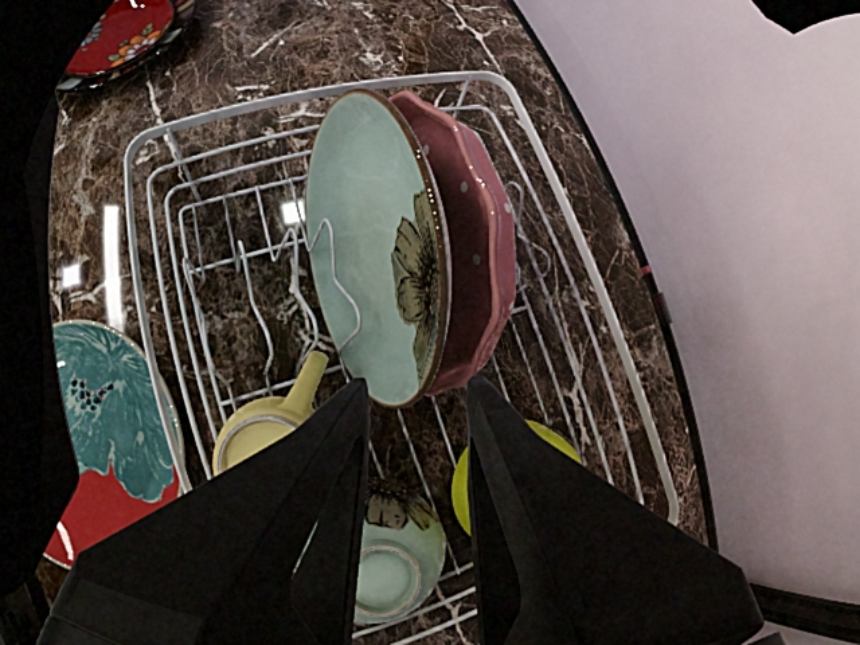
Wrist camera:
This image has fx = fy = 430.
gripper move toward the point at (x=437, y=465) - Right 0.4 inches, down 8.4 inches, forward 6.4 inches
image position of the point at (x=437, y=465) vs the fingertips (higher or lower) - Lower
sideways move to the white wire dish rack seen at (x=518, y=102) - Right 3.0 inches
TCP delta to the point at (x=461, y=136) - Right 0.7 inches, up 1.9 inches, forward 5.2 inches
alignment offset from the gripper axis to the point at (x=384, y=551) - Left 1.0 inches, down 7.2 inches
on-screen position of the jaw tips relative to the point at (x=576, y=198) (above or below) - Below
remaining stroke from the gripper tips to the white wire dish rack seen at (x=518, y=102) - 11.3 inches
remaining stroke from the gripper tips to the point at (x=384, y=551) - 2.4 inches
